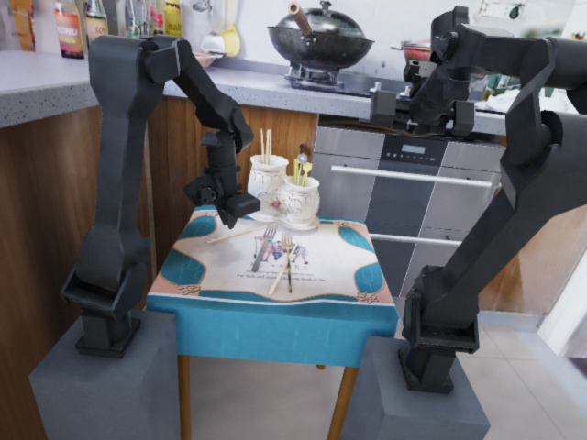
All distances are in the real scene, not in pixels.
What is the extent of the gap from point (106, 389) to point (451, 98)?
0.62m

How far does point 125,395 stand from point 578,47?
2.010ft

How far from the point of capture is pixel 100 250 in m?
0.45

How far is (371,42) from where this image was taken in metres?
1.16

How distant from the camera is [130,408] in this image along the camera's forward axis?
0.46 m

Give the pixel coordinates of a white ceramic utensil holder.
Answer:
(273, 183)

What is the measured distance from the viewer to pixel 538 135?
0.888 feet

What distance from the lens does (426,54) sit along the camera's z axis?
116.9cm

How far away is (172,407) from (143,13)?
1172 millimetres

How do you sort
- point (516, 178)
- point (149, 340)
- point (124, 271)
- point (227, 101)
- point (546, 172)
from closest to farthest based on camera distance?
point (546, 172) < point (516, 178) < point (124, 271) < point (149, 340) < point (227, 101)

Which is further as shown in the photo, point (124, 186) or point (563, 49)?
point (124, 186)

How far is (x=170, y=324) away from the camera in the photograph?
0.55 m

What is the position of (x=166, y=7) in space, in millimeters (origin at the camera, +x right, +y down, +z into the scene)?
(-481, -805, 1321)

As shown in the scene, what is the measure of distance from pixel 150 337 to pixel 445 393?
0.43 m

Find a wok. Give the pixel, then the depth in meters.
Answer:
[309, 37], 1.059 meters

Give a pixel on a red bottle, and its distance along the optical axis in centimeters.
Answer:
(70, 16), 100.7 centimeters

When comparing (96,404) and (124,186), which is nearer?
(124,186)

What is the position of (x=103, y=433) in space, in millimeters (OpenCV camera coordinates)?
(-267, 300, 490)

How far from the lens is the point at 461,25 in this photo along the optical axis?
0.45 m

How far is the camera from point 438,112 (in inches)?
22.76
